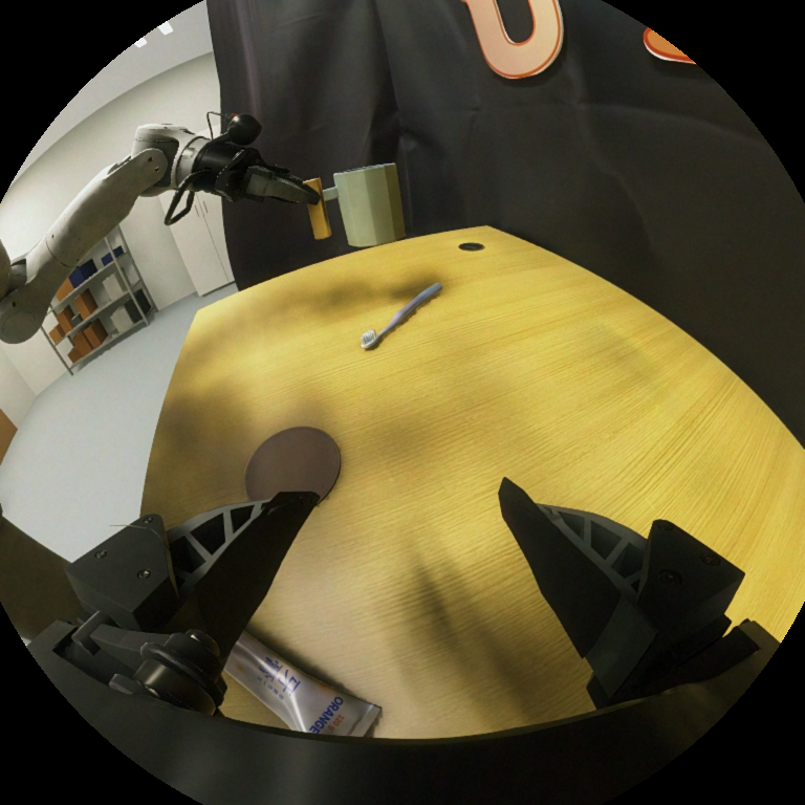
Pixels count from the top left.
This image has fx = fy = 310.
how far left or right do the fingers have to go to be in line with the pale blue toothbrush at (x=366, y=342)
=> 4.9cm left
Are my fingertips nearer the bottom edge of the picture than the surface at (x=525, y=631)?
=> no
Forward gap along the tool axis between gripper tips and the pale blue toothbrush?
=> 27.1cm
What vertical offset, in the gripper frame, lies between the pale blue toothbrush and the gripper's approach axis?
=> 7.6cm up
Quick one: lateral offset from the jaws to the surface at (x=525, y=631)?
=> 7.9cm right
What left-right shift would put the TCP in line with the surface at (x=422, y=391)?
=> 1.8cm right
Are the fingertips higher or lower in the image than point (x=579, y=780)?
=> higher
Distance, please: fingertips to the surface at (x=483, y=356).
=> 26.1cm
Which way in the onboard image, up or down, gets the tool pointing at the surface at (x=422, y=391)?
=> up
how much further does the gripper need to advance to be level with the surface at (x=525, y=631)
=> 1.6cm
